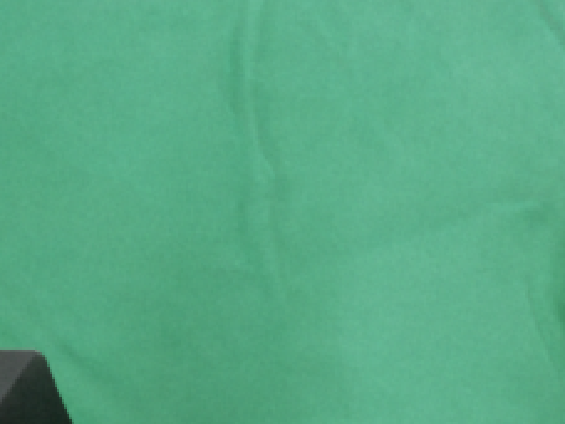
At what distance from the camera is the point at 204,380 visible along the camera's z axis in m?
0.405

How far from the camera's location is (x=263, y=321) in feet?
1.394

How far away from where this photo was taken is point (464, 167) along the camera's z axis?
497 mm

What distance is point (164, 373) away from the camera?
1.333 feet

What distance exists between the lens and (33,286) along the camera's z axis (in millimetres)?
431

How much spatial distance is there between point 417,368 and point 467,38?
29.8 cm

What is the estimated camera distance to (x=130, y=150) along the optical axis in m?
0.488

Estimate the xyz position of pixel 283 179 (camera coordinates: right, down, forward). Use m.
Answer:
(0.002, -0.023, 0.480)

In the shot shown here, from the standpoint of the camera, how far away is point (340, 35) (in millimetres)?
556

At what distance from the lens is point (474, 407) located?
0.400m

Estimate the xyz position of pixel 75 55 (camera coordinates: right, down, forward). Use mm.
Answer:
(-156, -119, 530)

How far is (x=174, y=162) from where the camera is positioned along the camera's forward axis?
48.5 cm

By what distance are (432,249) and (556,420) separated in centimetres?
13.3

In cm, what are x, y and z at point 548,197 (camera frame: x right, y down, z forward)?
(19.4, -1.1, 47.2)
